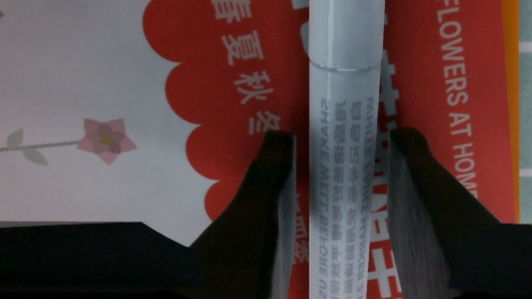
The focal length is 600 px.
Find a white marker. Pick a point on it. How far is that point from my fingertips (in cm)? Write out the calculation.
Where the fingertips would meet: at (341, 161), depth ≈ 13.7 cm
White marker: at (344, 134), depth ≈ 12.3 cm
Forward = object depth − fingertip depth = 12.3 − 13.7 = -1.4 cm
Right of the fingertips ≈ 0.0 cm
Down from the fingertips ≈ -0.7 cm
Total distance = √(forward² + right² + down²) = √((-1.4)² + 0.0² + (-0.7)²) = 1.6 cm
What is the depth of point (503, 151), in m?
0.14
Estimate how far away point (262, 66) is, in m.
0.13
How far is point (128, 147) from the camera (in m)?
0.14
